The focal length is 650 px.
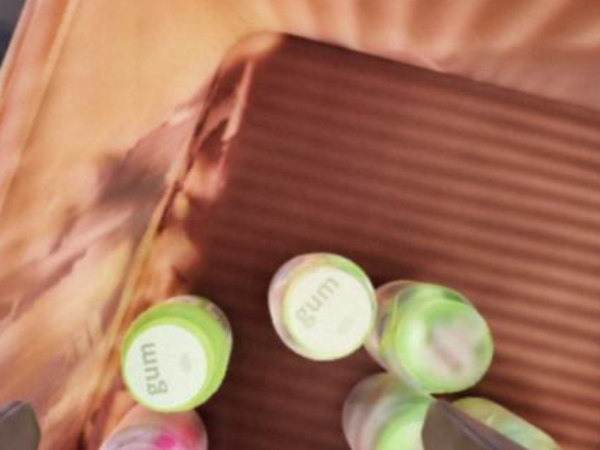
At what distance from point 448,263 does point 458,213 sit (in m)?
0.028

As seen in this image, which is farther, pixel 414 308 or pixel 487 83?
pixel 487 83

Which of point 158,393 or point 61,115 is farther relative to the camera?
point 158,393

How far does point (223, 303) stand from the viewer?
1.165 ft

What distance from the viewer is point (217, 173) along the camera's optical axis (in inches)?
14.11

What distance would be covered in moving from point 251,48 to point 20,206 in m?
0.198

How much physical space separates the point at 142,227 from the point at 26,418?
0.215 m

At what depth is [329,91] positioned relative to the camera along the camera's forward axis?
1.197 ft

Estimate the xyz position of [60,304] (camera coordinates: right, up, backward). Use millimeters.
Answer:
(-96, -32, -255)

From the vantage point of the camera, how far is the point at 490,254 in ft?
1.203

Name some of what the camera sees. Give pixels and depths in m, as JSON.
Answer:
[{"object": "small green container", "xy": [197, 307], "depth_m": 0.297}]

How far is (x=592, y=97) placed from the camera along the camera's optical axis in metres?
0.348

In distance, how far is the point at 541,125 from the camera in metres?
0.372

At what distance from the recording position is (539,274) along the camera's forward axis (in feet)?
1.207

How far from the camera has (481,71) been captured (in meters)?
0.349

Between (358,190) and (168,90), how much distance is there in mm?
123

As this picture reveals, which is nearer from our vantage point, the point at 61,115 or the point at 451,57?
the point at 61,115

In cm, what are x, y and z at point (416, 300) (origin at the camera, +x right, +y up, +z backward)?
(5.1, -3.3, -29.3)
